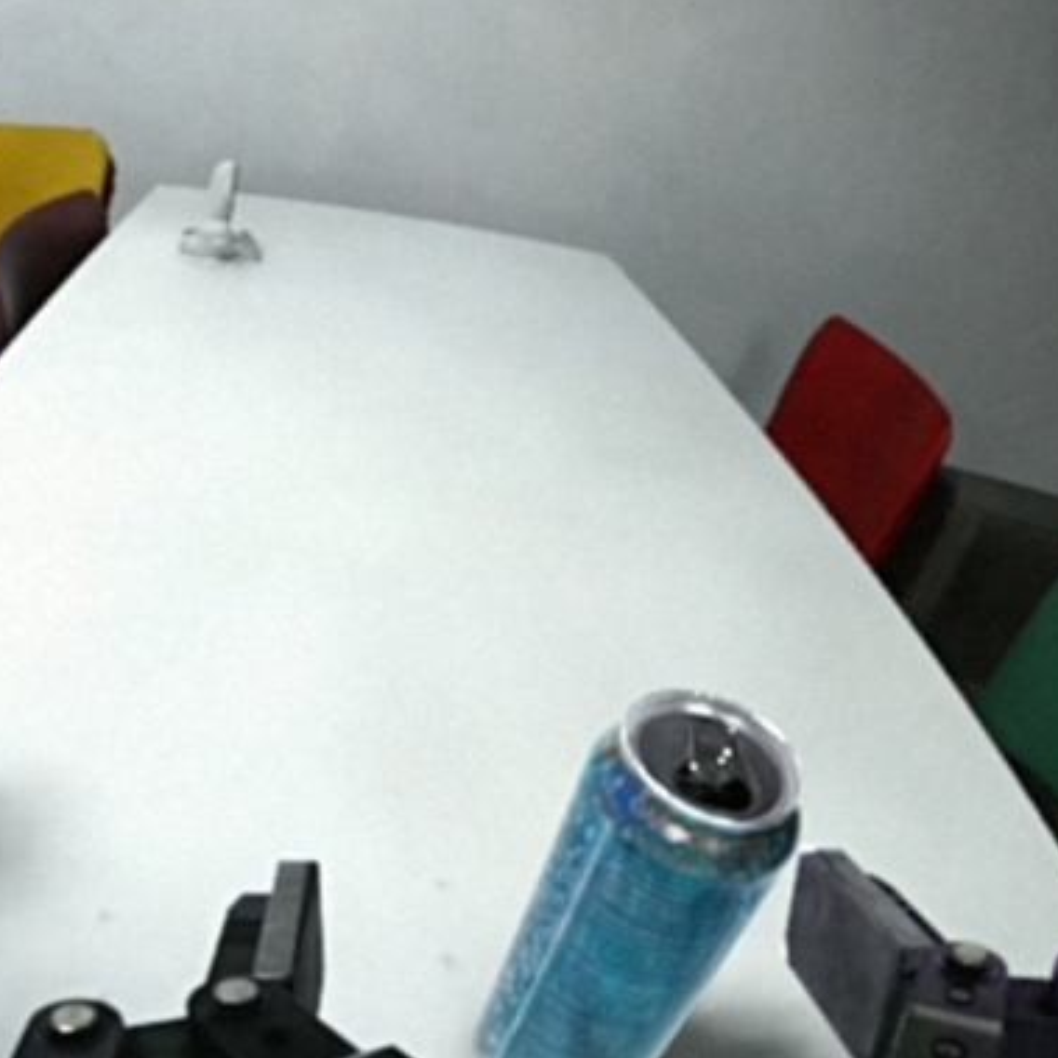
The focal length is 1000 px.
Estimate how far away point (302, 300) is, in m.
1.038
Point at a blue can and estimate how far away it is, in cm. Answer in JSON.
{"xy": [651, 903], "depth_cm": 25.6}
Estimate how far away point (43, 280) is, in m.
1.054
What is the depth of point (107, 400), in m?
0.750
